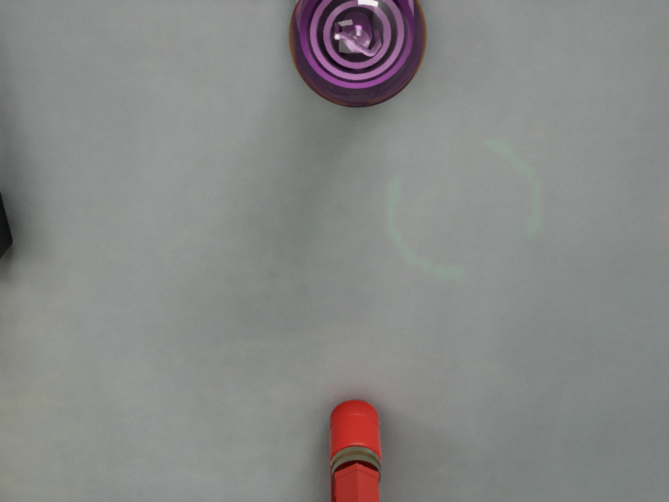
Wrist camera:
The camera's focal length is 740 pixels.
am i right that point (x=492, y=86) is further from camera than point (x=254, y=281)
No.
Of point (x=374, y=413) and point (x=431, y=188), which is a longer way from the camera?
point (x=374, y=413)
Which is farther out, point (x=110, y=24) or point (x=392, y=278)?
point (x=392, y=278)
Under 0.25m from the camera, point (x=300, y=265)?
Yes.
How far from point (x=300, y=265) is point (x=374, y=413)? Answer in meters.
0.045
